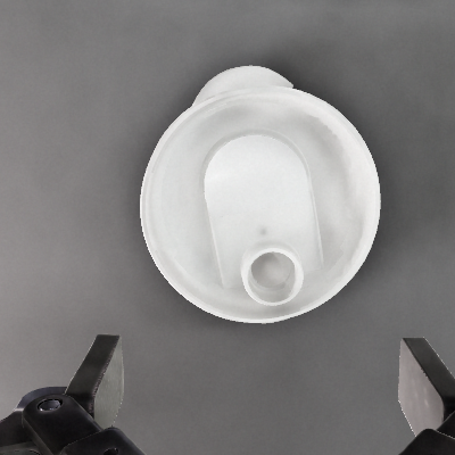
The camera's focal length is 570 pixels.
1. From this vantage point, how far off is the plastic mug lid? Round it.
8 inches.
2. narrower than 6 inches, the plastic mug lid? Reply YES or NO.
YES.
